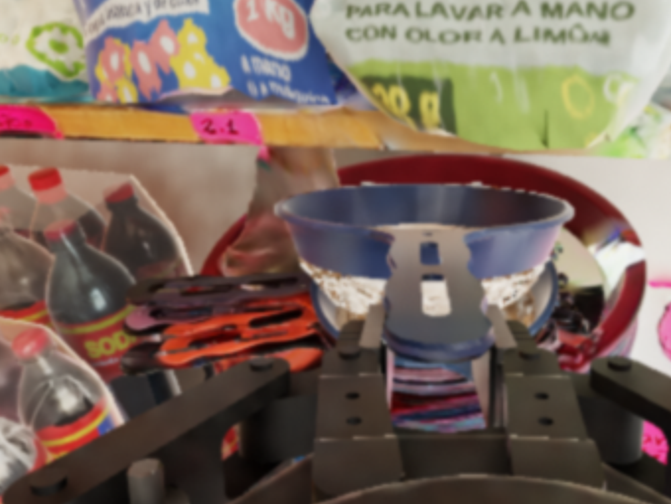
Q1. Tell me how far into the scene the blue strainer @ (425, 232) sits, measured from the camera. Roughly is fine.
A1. Roughly 25 centimeters.

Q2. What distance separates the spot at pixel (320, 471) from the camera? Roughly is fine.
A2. Looks like 9 centimeters.

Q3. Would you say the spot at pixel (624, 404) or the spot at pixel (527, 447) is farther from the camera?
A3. The spot at pixel (624, 404) is further.

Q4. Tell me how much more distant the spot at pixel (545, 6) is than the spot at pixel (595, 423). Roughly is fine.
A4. About 11 centimeters further away.

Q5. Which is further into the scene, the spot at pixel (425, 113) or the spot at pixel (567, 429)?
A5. I'd go with the spot at pixel (425, 113).

